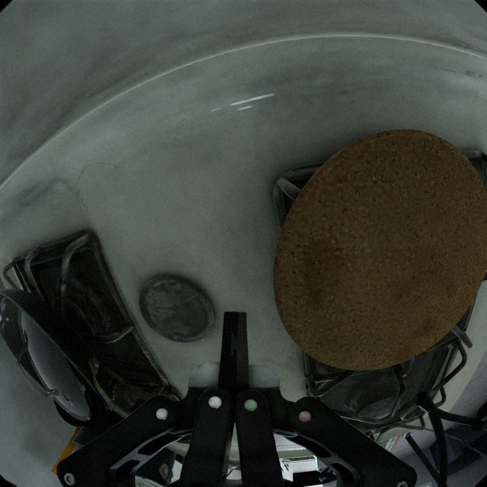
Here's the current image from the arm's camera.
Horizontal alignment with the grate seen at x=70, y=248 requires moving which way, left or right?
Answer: left
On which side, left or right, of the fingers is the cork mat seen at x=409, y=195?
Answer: right
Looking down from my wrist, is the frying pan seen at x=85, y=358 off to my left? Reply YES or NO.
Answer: YES.
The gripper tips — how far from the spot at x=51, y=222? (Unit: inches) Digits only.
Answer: 9.5
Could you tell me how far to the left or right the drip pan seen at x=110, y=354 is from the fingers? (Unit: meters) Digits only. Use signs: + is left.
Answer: 0.199
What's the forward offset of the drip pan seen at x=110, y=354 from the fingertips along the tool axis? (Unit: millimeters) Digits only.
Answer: 63
